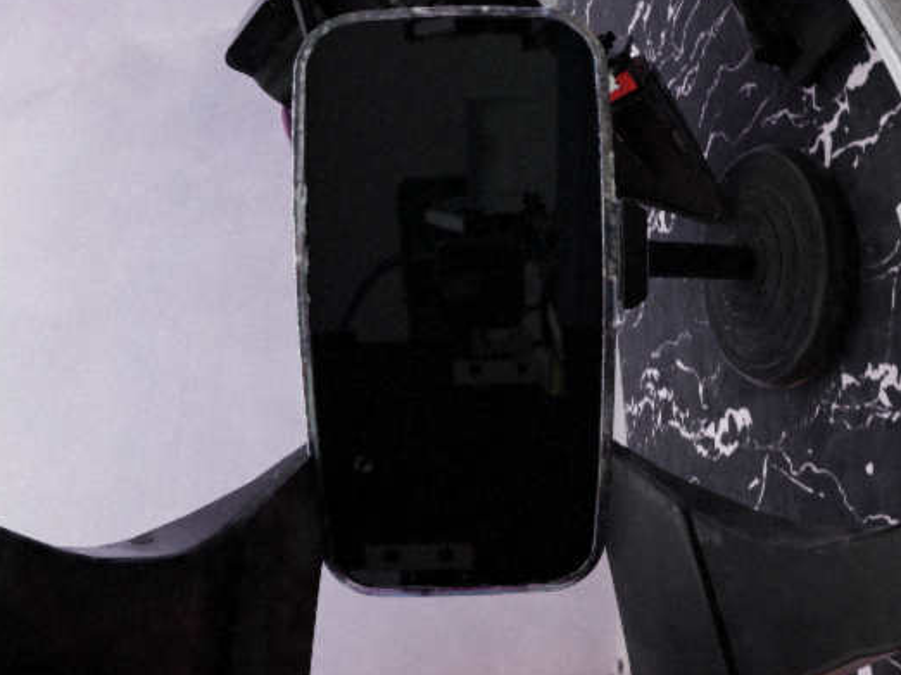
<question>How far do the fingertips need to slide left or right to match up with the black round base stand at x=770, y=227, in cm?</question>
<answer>right 13.4</answer>
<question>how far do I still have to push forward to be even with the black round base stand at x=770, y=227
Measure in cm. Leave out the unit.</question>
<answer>9.3</answer>
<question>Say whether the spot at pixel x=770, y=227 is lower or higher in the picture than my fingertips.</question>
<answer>higher</answer>
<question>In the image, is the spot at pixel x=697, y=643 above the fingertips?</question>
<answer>no</answer>
